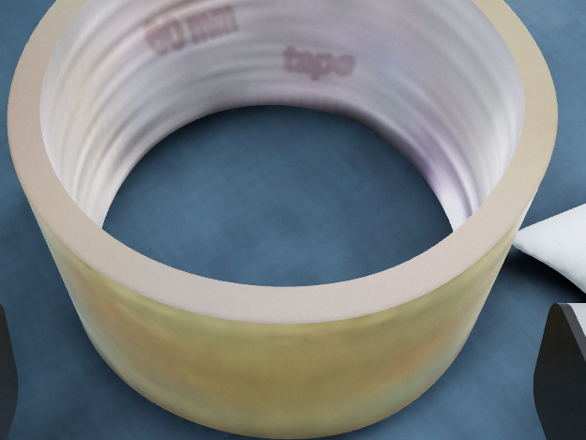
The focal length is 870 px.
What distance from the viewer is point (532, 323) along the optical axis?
0.614 ft

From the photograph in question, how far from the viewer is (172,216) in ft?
0.65

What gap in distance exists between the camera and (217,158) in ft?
0.68

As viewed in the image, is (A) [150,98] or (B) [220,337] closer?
(B) [220,337]

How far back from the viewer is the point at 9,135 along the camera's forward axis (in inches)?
5.38

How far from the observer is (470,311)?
6.05 inches

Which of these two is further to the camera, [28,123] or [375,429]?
[375,429]

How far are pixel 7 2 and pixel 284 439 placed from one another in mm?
138

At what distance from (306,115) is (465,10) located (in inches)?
2.50

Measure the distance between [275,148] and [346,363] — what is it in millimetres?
80

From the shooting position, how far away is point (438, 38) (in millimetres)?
169

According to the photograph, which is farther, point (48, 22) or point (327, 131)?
point (327, 131)

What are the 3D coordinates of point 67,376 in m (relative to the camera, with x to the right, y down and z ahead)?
(-0.046, 0.032, 0.178)

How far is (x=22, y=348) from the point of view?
18.0cm

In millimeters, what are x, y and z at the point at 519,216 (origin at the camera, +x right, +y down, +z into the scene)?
(34, -1, 133)

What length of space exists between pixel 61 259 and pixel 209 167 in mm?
71

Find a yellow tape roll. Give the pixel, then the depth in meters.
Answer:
[247, 37], 0.190 meters

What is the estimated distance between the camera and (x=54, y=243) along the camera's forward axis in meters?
0.13
